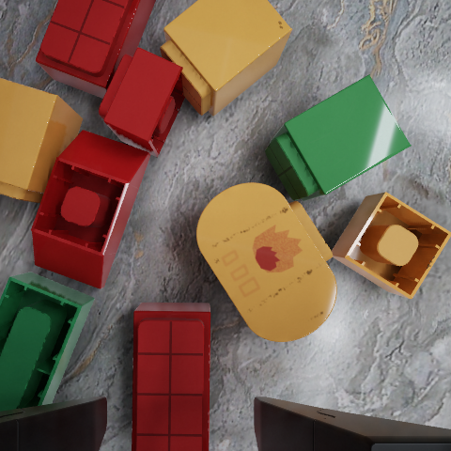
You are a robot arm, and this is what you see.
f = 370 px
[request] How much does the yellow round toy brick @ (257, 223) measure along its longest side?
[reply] 6.3 cm.
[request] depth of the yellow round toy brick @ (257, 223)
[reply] 14.3 cm.
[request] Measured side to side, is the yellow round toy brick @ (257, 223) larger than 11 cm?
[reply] No.
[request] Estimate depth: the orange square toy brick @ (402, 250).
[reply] 15.2 cm.
